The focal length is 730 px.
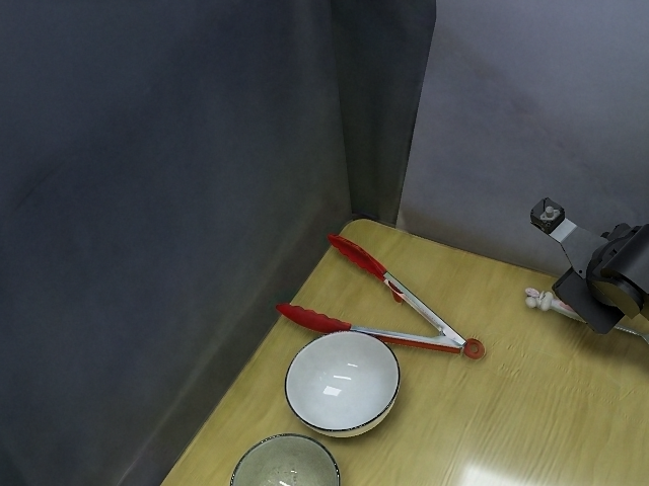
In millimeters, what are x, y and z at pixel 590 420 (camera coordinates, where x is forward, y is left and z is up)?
(790, -289, -193)

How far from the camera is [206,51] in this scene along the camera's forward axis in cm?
56.2

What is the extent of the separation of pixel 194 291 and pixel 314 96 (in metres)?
0.251

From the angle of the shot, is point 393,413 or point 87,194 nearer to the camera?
point 87,194

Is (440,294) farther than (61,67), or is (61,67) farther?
(440,294)

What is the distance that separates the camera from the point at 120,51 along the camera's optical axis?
47.7 cm

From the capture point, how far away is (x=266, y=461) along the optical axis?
0.783m

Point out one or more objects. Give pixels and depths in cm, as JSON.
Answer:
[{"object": "white bowl", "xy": [357, 388], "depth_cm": 85.1}]

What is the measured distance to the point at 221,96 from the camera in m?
0.607

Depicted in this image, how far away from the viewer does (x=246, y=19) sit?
1.930 ft

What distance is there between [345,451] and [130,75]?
0.500 meters

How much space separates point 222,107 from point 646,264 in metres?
0.388

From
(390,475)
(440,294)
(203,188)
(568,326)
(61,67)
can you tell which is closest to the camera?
(61,67)

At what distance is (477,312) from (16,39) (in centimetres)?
64.5

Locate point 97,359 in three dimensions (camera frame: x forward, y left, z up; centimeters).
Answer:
(60.1, 18.7, -9.7)

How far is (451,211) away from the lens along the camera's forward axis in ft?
3.030

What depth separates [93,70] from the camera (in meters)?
0.464

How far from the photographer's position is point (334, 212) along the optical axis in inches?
39.05
